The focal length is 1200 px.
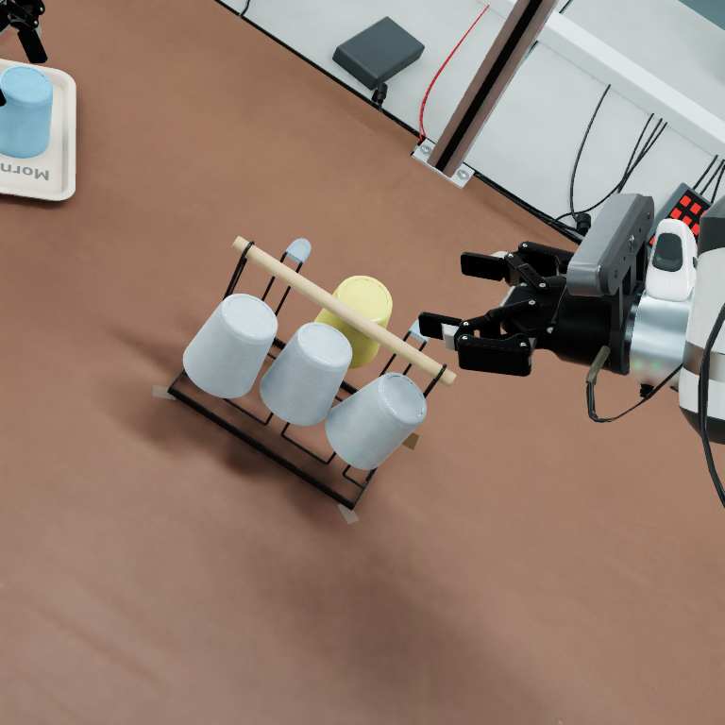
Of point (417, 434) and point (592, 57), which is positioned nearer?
point (417, 434)

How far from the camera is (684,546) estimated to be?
1376 millimetres

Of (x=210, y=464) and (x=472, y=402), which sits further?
(x=472, y=402)

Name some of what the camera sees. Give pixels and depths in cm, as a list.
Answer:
- pale grey cup (237, 351): 111.4 cm
- black wire cup rack (278, 268): 115.0 cm

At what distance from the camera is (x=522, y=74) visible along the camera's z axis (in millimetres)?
1820

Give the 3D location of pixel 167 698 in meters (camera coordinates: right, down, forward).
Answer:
(-0.171, 0.295, 1.056)

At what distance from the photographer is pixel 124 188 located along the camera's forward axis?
1.386 m

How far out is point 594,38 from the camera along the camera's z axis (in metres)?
1.885

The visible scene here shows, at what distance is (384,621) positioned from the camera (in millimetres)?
1179

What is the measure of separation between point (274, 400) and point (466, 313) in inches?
15.26

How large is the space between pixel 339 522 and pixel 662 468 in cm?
43.6

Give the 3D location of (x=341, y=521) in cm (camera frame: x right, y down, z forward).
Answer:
(-2.2, 16.3, 122.8)

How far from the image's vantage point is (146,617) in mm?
1093

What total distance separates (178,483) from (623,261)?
51.1cm

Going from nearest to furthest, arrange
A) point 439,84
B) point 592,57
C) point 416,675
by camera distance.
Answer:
point 416,675 < point 439,84 < point 592,57

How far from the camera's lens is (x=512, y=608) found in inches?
48.87

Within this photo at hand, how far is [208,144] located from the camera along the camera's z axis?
1.477m

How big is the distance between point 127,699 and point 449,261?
0.702m
